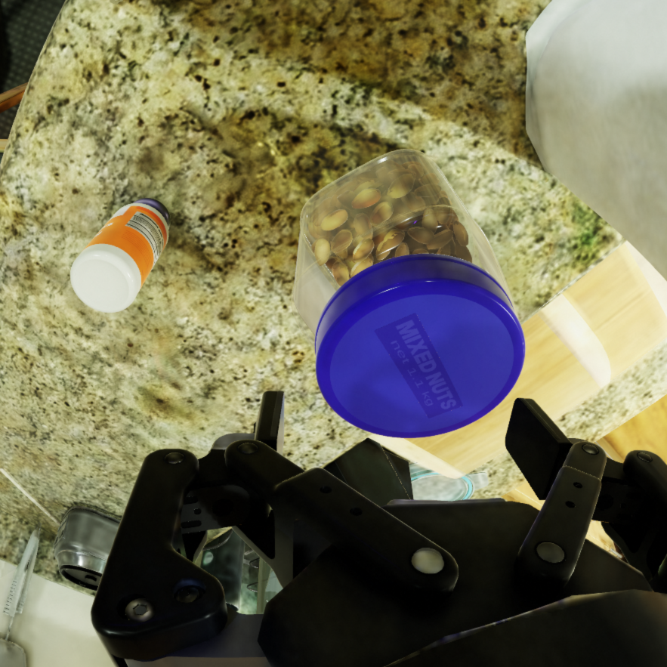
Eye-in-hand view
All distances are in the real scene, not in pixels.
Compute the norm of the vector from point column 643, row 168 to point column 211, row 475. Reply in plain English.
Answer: The distance from point column 643, row 168 to point column 211, row 475 is 228mm.
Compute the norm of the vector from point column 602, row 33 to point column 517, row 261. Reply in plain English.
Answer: The distance from point column 602, row 33 to point column 517, row 261 is 225mm.
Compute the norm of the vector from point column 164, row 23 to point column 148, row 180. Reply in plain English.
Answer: The distance from point column 164, row 23 to point column 148, row 180 is 129mm.
